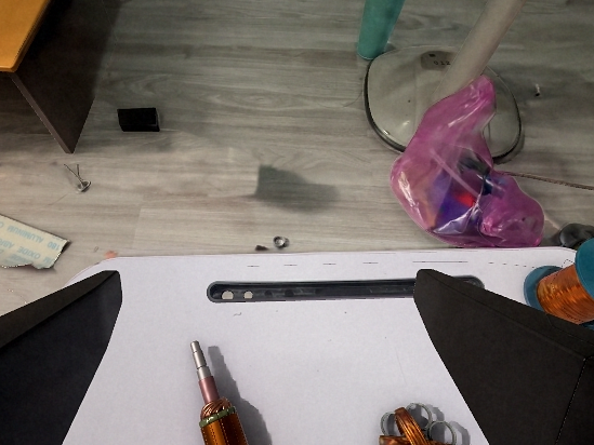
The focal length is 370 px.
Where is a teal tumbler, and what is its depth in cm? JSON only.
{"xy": [375, 25], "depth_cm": 85.0}
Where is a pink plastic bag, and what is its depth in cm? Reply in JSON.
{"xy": [457, 149], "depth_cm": 59.9}
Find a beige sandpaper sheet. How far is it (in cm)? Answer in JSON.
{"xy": [13, 247], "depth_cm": 65.5}
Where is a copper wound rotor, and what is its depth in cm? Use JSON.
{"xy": [213, 414], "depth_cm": 30.1}
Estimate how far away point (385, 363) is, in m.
0.351
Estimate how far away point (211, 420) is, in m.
0.296
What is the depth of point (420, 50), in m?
0.913
